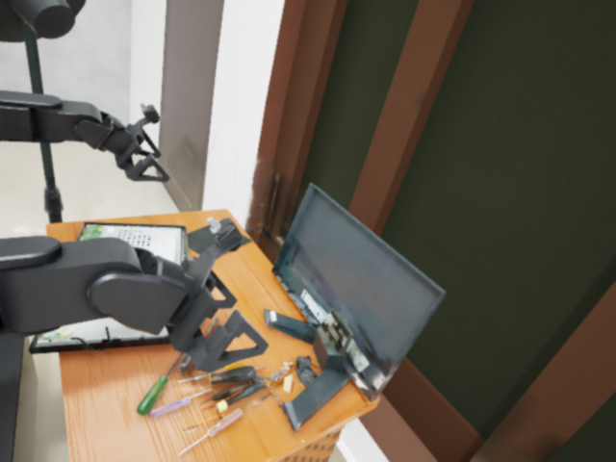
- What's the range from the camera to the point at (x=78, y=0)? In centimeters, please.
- about 98.0 cm
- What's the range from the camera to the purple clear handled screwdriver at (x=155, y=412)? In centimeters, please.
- about 52.4 cm
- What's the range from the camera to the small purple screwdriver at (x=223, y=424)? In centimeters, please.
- about 53.0 cm
